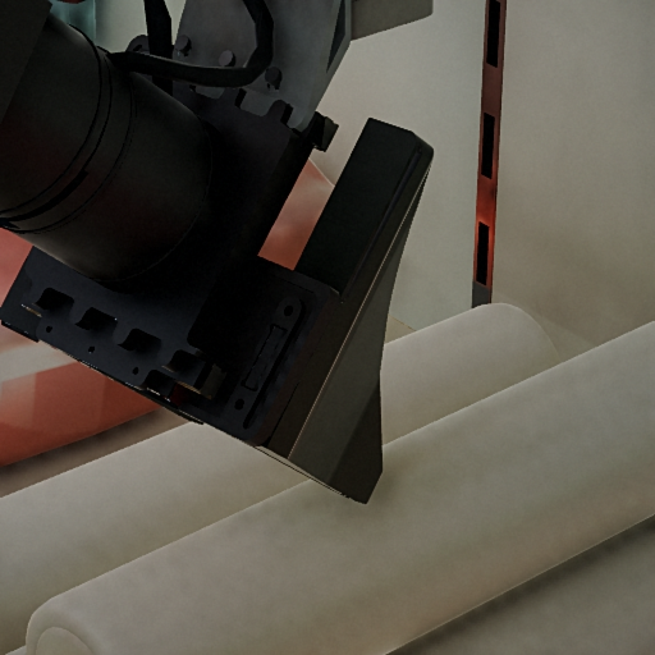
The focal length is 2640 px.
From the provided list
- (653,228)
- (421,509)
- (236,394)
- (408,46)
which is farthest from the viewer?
(408,46)

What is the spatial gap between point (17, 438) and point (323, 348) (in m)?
0.325

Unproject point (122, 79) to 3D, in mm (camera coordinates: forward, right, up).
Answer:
(723, -56, 68)

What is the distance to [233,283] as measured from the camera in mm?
751

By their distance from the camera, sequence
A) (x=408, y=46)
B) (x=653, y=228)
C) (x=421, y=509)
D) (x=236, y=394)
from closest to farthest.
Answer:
1. (x=236, y=394)
2. (x=421, y=509)
3. (x=653, y=228)
4. (x=408, y=46)

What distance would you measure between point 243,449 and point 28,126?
29.0 centimetres

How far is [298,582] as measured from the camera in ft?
2.672

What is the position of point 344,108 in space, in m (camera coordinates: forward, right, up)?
(1.146, 0.007, 0.095)

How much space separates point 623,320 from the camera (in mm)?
1048

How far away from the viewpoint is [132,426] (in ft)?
3.560

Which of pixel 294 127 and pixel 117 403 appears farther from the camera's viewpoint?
pixel 117 403

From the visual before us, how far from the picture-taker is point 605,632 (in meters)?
0.874

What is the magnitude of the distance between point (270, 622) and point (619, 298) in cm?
29.2

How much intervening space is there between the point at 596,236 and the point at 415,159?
0.304 m

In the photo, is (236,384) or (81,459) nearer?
(236,384)

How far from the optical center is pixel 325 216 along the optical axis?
2.496ft

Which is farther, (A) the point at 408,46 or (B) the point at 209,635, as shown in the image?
(A) the point at 408,46

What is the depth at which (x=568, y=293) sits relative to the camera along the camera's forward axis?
1.069 metres

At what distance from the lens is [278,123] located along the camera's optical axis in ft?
2.475

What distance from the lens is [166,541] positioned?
93.4 cm

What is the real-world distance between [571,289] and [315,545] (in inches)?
10.89

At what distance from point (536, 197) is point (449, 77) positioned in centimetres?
6.4

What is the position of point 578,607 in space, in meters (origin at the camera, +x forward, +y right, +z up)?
(0.877, 0.084, -0.093)
